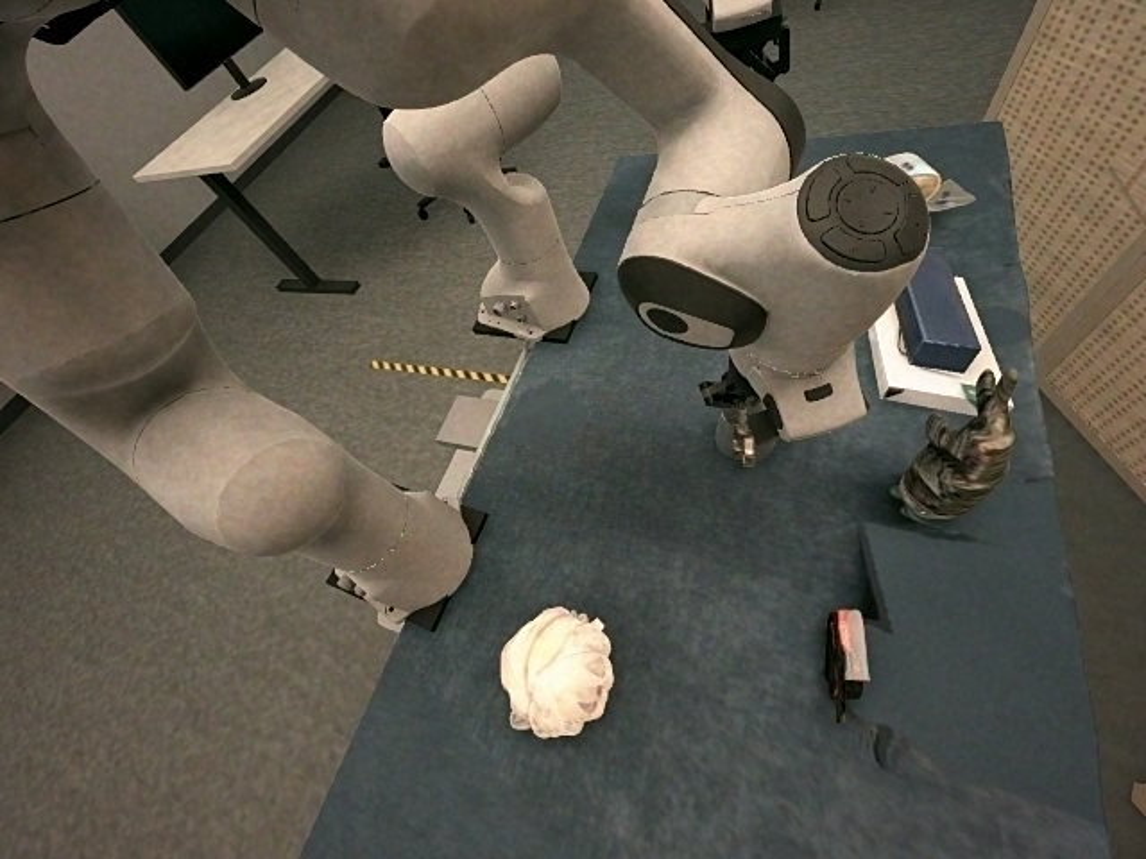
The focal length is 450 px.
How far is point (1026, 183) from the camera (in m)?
1.075
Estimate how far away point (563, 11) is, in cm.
23.8
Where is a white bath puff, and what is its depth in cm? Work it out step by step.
Pixel: (543, 680)
Edge pixels: (501, 677), (612, 666)
Size in pixels = √((612 - 501)² + (677 - 666)²) = 112 px
True size ≈ 11.9 cm
Depth = focal length · true size / size in pixels = 450 · 11.9 / 112 = 47.8 cm
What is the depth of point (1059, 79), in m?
0.946
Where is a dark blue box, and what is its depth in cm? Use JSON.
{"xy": [940, 358], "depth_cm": 56.8}
